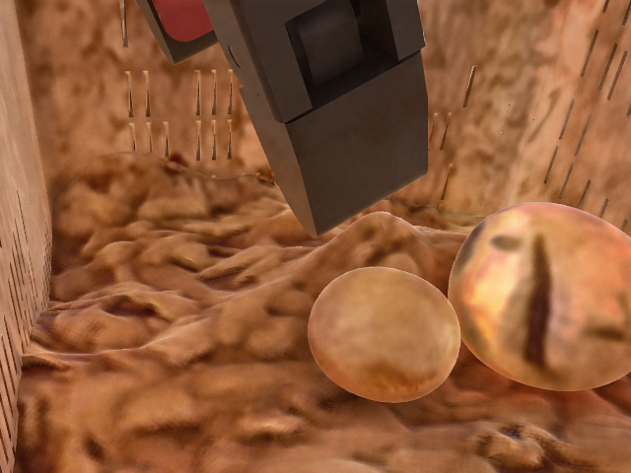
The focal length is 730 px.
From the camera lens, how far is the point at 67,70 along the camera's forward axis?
422mm

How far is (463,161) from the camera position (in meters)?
0.528

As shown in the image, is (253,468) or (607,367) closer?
(253,468)

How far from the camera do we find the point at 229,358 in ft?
1.001

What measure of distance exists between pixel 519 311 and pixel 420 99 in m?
0.119

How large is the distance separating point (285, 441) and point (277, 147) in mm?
124

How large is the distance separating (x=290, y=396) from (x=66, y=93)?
246mm

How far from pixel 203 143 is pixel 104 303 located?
151 mm

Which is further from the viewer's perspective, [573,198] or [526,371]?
[573,198]

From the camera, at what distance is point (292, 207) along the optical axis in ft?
0.719

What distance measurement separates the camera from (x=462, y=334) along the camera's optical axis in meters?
0.297

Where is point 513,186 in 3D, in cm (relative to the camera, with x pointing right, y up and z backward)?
(14.5, 3.6, -53.4)

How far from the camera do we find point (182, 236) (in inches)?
17.10

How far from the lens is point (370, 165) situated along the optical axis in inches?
7.64

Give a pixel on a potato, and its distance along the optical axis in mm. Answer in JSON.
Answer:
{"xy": [379, 351], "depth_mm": 264}

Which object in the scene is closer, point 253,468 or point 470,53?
point 253,468

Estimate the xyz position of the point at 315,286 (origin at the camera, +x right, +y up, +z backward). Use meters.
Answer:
(0.000, -0.023, -0.343)

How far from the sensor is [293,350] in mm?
314
